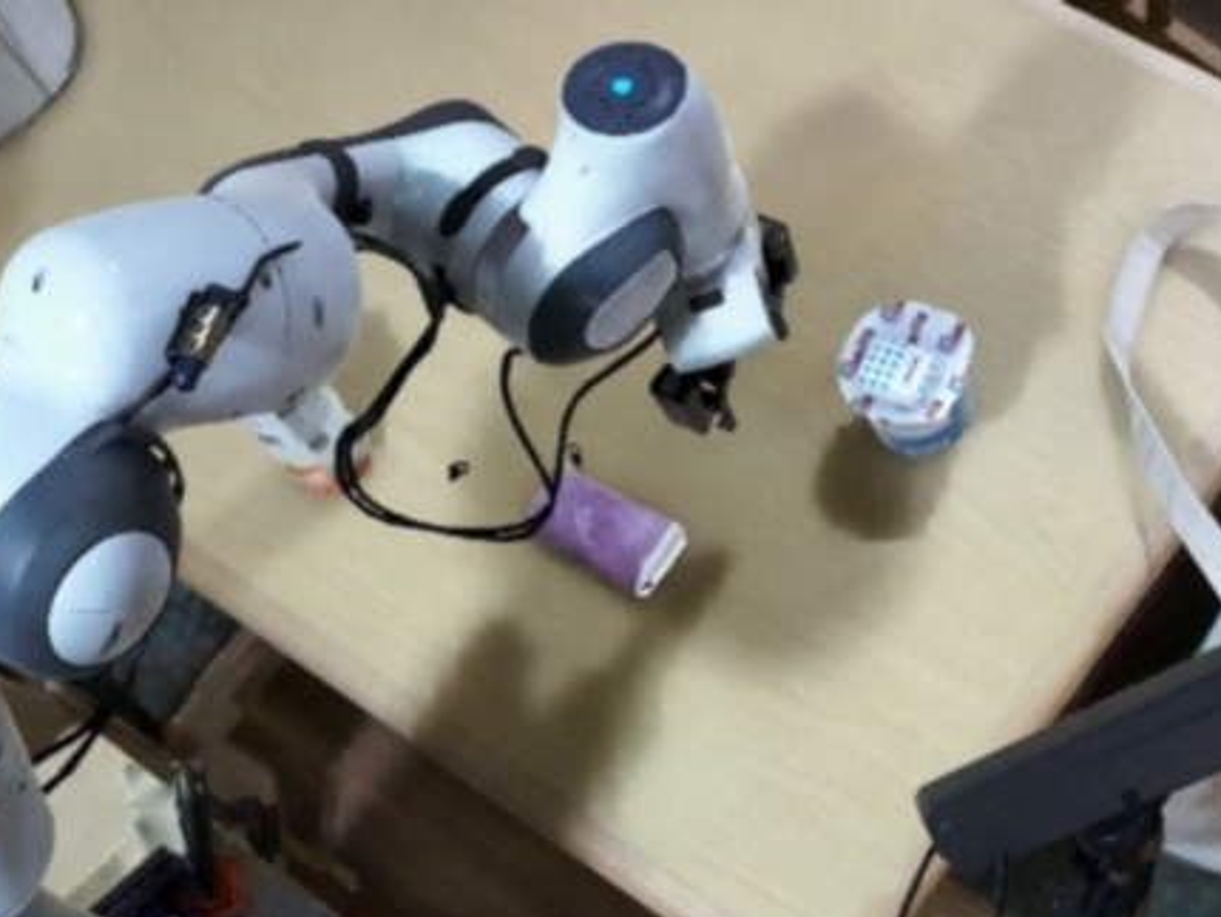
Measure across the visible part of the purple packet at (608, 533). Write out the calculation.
Physical size ~ 5.8 cm
Edge pixels: (590, 569), (626, 499)
Size in the image = sqrt((626 - 590)**2 + (569 - 499)**2) = 79 px
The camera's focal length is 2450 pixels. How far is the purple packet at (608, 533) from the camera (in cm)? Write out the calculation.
Depth = focal length * physical size / size in the image = 2450 * 5.8 / 79 = 179.9 cm
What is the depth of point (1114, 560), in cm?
174.2
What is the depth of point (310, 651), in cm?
184.7
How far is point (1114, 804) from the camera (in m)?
1.079
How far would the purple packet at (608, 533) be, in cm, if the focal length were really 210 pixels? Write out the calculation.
Depth = focal length * physical size / size in the image = 210 * 5.8 / 79 = 15.4 cm
